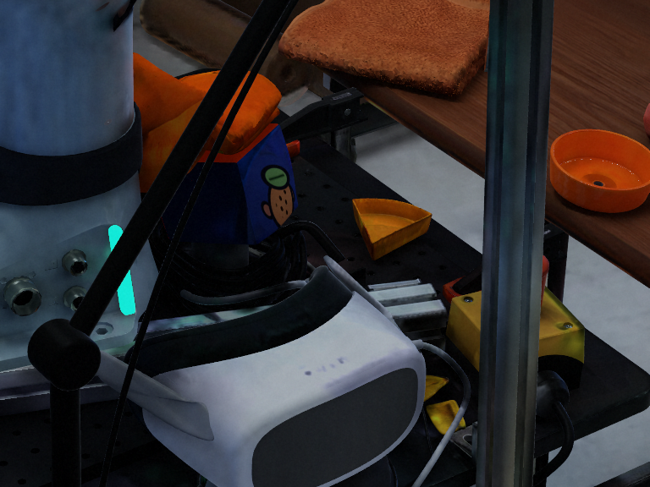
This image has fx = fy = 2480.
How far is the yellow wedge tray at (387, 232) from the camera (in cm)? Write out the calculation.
Actual size ≈ 5.2 cm
Edges: (359, 231), (417, 207)
Size in pixels = √((417 − 359)² + (231 − 207)²) = 63 px
Depth = focal length × actual size ÷ size in pixels = 2480 × 5.2 ÷ 63 = 204.7 cm
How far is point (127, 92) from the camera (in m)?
1.72
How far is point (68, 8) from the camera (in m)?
1.61
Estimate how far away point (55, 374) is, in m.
1.44
